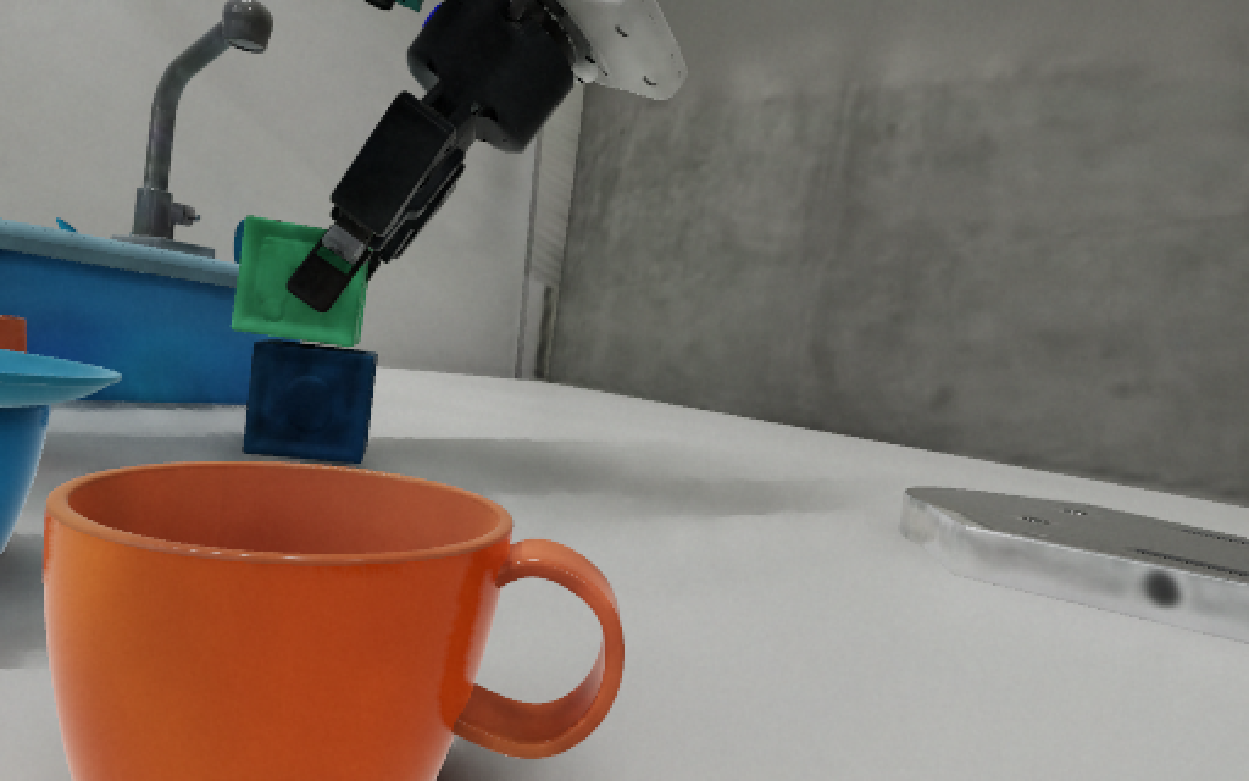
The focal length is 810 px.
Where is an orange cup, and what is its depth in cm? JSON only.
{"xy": [298, 577], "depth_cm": 8.5}
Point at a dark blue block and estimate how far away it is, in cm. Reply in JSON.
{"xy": [320, 396], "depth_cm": 38.9}
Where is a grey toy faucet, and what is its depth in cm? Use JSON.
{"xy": [159, 215], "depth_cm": 65.6}
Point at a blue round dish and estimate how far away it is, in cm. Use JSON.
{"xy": [18, 381], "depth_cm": 15.1}
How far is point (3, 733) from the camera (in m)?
0.12
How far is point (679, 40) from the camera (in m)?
1.39
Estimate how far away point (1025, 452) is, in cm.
97.1
